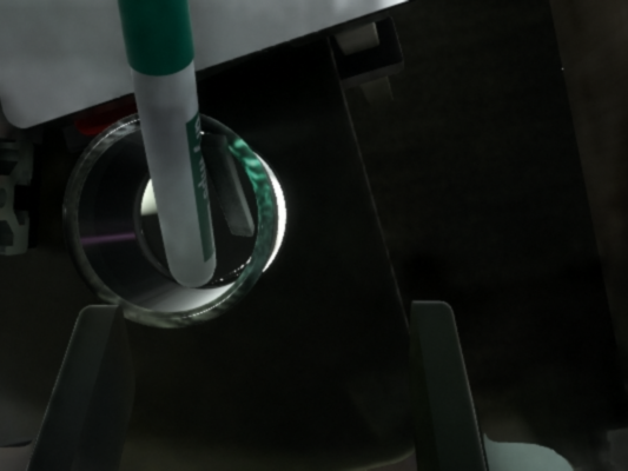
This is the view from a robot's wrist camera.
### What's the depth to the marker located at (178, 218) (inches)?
Around 9 in

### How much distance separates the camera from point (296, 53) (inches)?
Around 11 in

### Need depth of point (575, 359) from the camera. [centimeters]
Around 111 cm

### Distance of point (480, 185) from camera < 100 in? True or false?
True

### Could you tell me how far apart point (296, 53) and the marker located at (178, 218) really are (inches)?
Around 3 in

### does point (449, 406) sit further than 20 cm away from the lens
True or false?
False

